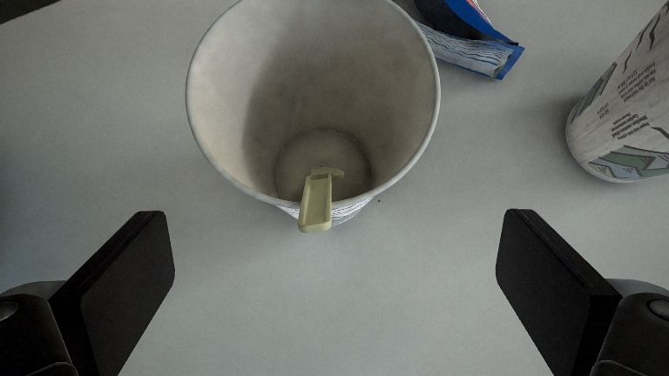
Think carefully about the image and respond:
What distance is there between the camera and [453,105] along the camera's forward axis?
10.51 inches

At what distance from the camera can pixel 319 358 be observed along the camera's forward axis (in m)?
0.23

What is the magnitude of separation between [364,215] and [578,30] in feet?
0.64

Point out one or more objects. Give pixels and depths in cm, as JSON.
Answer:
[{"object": "pale yellow utensil", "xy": [310, 204], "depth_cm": 12.6}]

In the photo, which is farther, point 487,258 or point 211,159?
point 487,258

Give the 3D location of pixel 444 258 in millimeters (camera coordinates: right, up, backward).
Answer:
(64, -41, -242)

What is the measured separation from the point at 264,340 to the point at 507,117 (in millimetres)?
200

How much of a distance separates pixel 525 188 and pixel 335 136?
0.12m

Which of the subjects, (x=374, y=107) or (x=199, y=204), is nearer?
(x=374, y=107)

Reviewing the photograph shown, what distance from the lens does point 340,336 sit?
23.1 cm

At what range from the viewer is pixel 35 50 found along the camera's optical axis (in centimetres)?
27.8

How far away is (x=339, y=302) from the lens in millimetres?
236

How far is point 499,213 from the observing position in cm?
24.9

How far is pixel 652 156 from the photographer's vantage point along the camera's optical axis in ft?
0.67

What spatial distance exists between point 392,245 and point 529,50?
0.526 feet

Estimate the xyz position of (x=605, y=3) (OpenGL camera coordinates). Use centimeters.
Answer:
(18.6, 12.7, -28.6)

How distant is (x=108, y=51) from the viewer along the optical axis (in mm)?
278

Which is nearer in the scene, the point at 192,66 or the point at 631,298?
the point at 631,298
